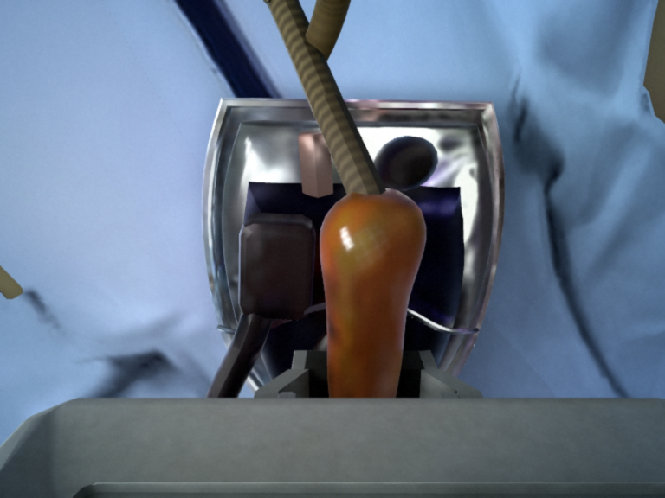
Query: What's the camera's distance to point (487,285)?
Result: 27.6 cm
Query: Not the pixel distance, the real one: how far is point (339,393) from point (487,285)?
Result: 12.6 cm
Query: What's the camera's distance to point (634,99)?
Result: 28.7 cm
Query: How far from the camera would you say point (325,376) is?
Result: 19.4 cm
Query: How much farther into the scene does point (463,249) lie than point (339,393)?
Result: 7.1 cm
Query: What's the range from the camera to point (74,291)?
Result: 31.2 cm
